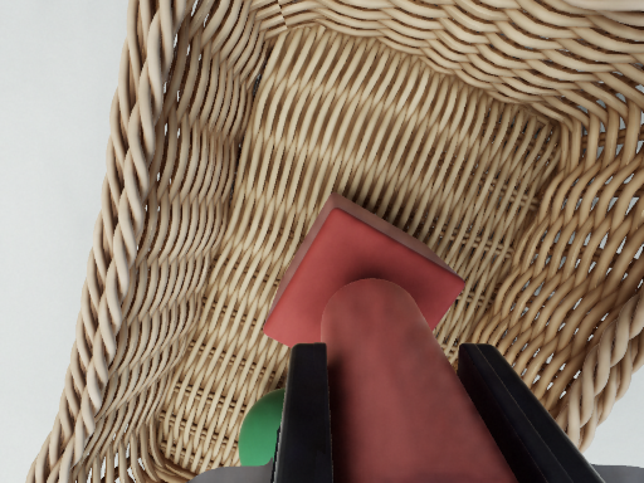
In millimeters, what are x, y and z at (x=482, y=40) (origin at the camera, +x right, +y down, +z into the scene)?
(57, -71, 124)

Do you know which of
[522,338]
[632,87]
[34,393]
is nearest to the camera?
[632,87]

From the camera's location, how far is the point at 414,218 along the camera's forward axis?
0.520ft

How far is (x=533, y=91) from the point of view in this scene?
137 millimetres

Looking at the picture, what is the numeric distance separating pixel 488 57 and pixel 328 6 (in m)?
0.06

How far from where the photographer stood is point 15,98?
0.16 metres

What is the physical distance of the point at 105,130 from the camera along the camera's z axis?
16.6 centimetres

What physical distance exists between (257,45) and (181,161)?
2.23 inches

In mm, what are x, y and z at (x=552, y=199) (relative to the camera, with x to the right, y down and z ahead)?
(105, -19, 159)

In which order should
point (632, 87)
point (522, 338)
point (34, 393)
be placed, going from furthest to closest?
point (34, 393) > point (522, 338) > point (632, 87)

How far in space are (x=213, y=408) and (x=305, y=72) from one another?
17.2 cm

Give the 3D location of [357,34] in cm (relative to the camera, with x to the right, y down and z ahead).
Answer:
(1.4, -8.3, 14.0)

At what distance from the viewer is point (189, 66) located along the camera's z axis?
0.12 metres

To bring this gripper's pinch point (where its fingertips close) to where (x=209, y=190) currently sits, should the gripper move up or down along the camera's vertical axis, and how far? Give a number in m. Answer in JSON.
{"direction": "up", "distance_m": 0.051}

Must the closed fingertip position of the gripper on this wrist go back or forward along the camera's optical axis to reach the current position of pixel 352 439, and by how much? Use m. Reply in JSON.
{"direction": "back", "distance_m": 0.026}

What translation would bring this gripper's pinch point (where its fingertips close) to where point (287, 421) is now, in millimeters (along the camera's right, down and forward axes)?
(-19, -5, -25)

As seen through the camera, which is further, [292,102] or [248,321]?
[248,321]

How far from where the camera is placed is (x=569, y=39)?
0.372ft

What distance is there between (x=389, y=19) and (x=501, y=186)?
8.6 centimetres

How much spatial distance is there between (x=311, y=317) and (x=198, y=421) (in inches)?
4.96

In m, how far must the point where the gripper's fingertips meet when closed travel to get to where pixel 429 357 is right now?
0.02

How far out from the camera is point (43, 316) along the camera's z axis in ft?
0.62

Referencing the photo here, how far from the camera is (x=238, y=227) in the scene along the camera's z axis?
0.532 ft

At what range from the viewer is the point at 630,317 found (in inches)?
4.60

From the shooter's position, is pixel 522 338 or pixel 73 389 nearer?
pixel 73 389

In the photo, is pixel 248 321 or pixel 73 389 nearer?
pixel 73 389

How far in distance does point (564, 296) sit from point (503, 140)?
2.81 inches
